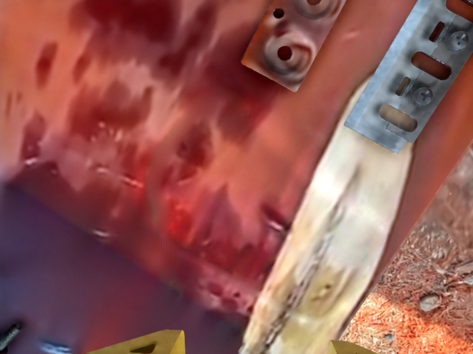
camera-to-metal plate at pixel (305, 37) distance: 6.3 in
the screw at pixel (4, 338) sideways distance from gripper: left by 5.4 in
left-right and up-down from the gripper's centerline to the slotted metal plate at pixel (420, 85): right by 2.8 in / up by 2.0 in
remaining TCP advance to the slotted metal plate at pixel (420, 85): 4.1 in
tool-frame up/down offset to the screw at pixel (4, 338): down by 3.3 in
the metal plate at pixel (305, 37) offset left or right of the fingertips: right by 0.7 in
